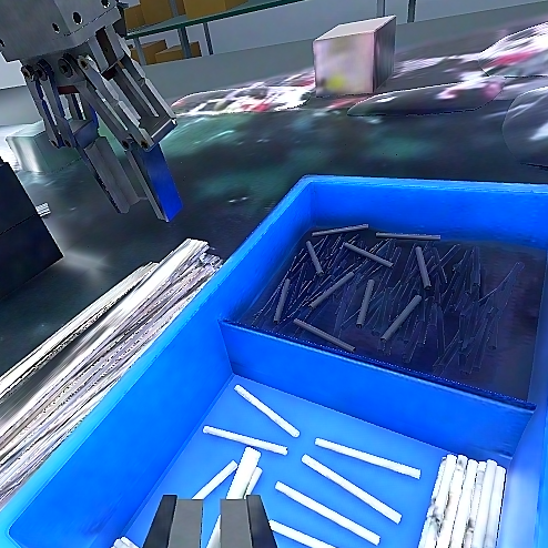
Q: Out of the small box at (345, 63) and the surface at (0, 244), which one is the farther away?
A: The small box at (345, 63)
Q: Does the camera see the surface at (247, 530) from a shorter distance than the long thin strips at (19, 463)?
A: Yes
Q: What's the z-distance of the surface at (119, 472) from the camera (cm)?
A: 20.7 centimeters
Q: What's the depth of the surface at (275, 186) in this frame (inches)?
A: 23.5 inches
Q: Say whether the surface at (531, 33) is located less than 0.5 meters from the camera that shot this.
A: No
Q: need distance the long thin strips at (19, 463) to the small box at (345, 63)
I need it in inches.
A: 34.7 inches
